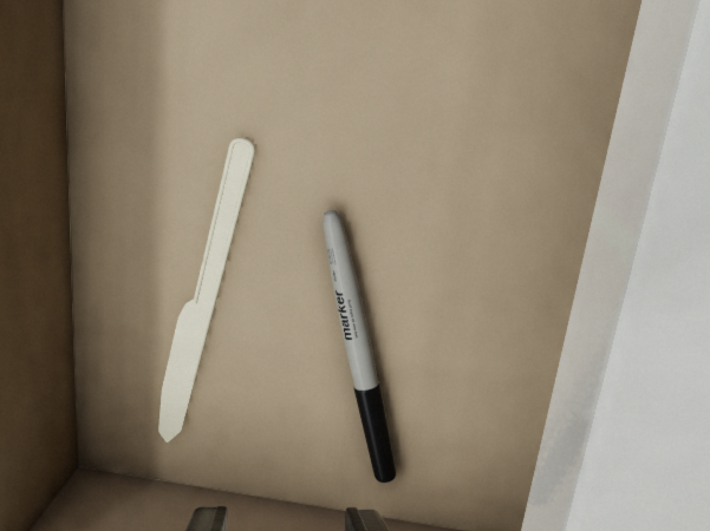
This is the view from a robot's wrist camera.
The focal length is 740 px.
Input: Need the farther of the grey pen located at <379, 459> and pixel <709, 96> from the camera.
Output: grey pen located at <379, 459>
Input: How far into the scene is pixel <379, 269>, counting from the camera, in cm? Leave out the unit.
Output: 34.2
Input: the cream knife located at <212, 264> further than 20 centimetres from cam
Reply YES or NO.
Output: YES.
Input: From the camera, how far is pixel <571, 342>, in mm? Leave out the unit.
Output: 195
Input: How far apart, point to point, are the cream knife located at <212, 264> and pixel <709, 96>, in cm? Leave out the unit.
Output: 24.1
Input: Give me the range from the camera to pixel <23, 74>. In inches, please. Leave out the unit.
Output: 11.3
